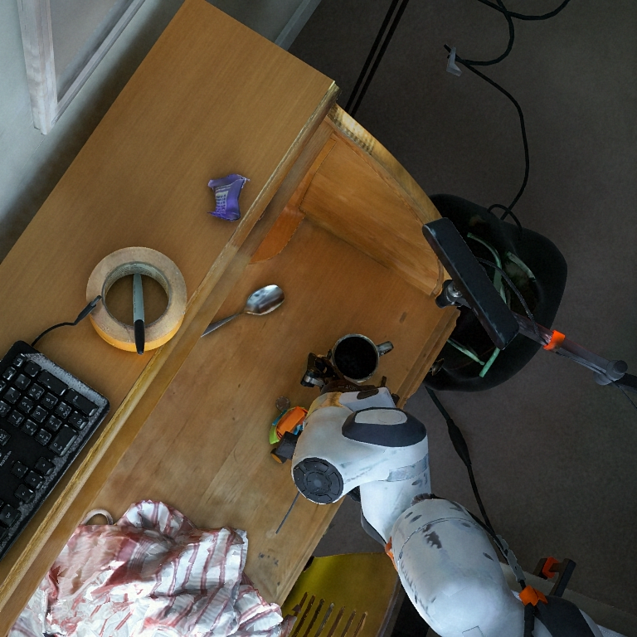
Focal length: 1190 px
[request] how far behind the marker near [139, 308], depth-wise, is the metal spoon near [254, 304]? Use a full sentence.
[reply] The metal spoon near [254, 304] is farther from the camera than the marker near [139, 308] by 1.6 feet.
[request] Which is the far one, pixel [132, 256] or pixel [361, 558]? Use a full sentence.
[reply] Comparing how far pixel [132, 256] and pixel [361, 558] are from the camera, the farther is pixel [361, 558].
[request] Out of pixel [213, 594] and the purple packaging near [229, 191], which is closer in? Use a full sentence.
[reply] Pixel [213, 594] and the purple packaging near [229, 191] differ in depth, and the closer of them is the purple packaging near [229, 191].
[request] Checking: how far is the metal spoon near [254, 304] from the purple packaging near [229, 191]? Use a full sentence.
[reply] The distance separating the metal spoon near [254, 304] and the purple packaging near [229, 191] is roughly 1.5 feet.
